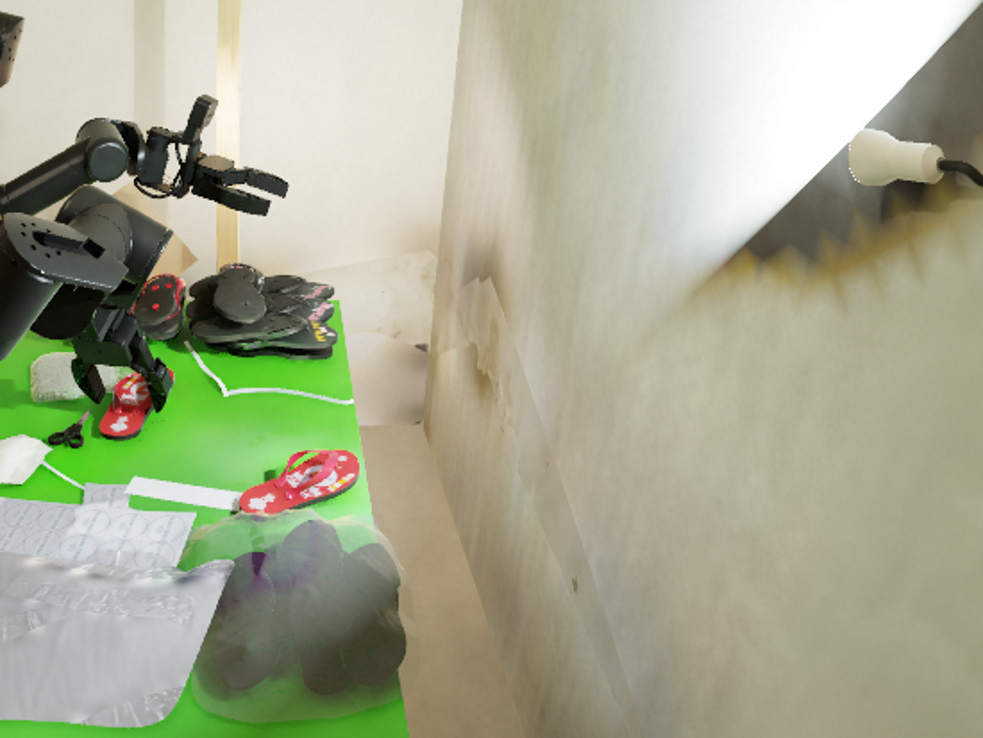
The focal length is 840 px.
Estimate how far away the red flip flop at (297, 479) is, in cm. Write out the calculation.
Actual size ~ 16.4 cm
Edges: (239, 498), (359, 461)
Size in pixels = sqrt((359 - 239)**2 + (498 - 461)**2) = 126 px
Distance = focal length * actual size / size in pixels = 840 * 16.4 / 126 = 109.3 cm
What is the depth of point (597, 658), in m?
1.381
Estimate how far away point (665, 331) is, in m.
1.114
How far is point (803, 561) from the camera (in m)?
0.820
